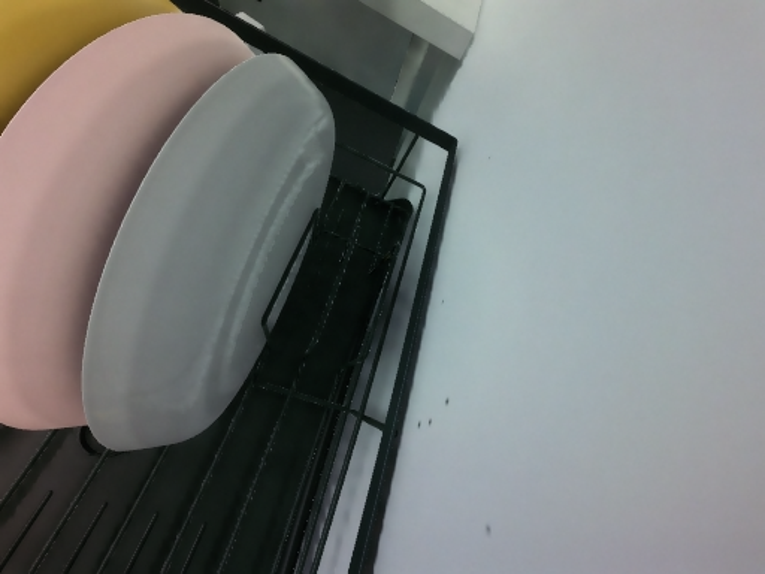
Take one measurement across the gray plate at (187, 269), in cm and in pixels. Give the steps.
Actual span ≈ 13.1 cm
Edges: (125, 451), (285, 56)
Span in pixels = √((285 - 125)² + (451 - 56)²) = 426 px
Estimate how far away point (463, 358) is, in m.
0.096
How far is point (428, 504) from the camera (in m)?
0.084
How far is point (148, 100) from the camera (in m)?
0.063
